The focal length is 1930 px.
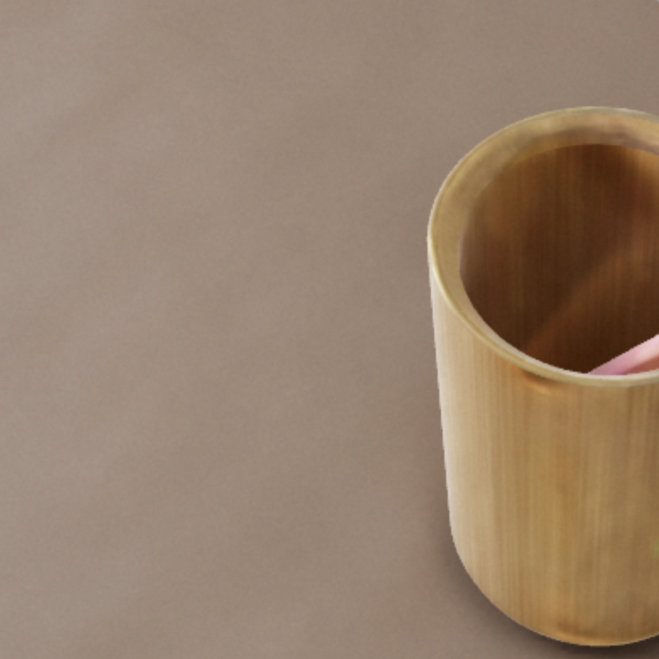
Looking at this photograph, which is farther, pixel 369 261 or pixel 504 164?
pixel 369 261

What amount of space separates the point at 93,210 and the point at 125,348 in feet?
0.19

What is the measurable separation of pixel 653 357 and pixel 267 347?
18.9cm

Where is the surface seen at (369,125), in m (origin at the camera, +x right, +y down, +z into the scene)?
(0.013, -0.068, 0.647)

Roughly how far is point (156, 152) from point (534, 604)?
222 millimetres

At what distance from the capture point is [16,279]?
0.62 meters

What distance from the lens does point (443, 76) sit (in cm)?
65.7

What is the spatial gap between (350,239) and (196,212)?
53mm

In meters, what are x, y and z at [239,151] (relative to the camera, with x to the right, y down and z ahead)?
(-0.030, -0.060, 0.645)

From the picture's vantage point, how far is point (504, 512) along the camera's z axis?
0.48 metres

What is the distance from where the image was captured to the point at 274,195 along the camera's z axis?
2.075 feet

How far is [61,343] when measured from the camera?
0.60m

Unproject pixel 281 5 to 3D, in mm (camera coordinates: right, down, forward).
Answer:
(-17, -114, 684)

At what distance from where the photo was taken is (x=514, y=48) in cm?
66.3

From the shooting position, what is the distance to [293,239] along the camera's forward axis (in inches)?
24.44

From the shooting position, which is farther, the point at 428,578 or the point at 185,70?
the point at 185,70

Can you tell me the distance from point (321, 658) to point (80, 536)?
0.08m

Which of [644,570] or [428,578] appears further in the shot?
[428,578]

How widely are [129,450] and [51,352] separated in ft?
0.15

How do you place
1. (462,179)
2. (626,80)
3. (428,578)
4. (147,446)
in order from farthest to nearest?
(626,80) → (147,446) → (428,578) → (462,179)

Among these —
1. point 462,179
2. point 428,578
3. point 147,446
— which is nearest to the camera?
point 462,179

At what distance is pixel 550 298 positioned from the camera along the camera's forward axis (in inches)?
20.30

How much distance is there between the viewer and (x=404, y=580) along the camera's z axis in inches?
21.40
